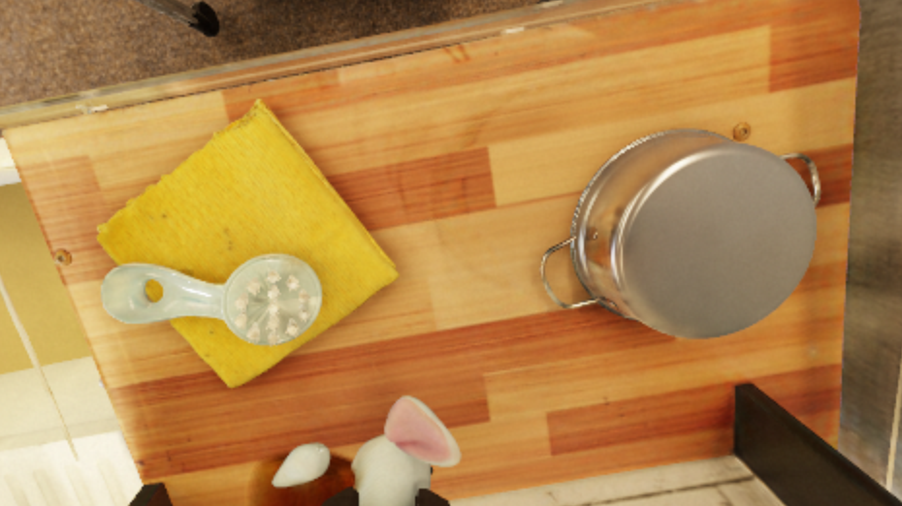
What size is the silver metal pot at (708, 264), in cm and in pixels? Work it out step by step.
True size: about 9.1 cm
Edge pixels: (659, 331), (707, 131)
Size in pixels = sqrt((707 - 659)^2 + (331 - 131)^2) = 206 px
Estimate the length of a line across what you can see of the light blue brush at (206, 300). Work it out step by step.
True size: about 9.8 cm
Edge pixels: (100, 300), (321, 300)
Size in pixels = 321 - 100 = 221 px
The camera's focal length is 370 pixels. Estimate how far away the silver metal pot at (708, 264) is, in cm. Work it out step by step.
Distance = focal length * true size / size in pixels = 370 * 9.1 / 206 = 16.3 cm
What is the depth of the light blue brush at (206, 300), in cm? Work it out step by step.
Distance = focal length * true size / size in pixels = 370 * 9.8 / 221 = 16.4 cm
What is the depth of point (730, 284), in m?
0.154
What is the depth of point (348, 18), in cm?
64.2
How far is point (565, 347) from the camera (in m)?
0.193
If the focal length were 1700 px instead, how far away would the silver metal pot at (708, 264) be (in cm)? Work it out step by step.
Distance = focal length * true size / size in pixels = 1700 * 9.1 / 206 = 75.1 cm
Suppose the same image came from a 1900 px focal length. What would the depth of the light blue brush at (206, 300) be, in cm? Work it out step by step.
Distance = focal length * true size / size in pixels = 1900 * 9.8 / 221 = 84.3 cm
